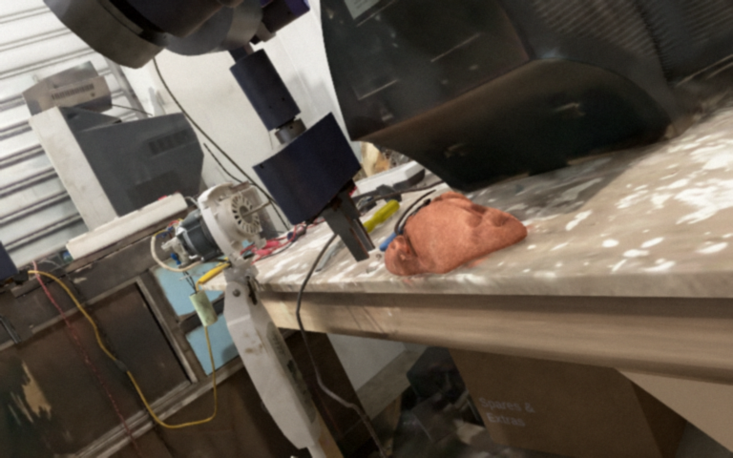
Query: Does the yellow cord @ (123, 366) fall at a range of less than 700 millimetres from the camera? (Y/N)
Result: N.
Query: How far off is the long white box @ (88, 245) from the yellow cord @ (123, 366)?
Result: 324 millimetres.
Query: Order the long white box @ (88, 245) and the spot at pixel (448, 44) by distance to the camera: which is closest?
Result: The spot at pixel (448, 44).
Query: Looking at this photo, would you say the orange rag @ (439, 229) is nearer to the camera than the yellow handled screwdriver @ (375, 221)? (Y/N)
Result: Y.
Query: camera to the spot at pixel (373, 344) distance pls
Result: 2279 millimetres.
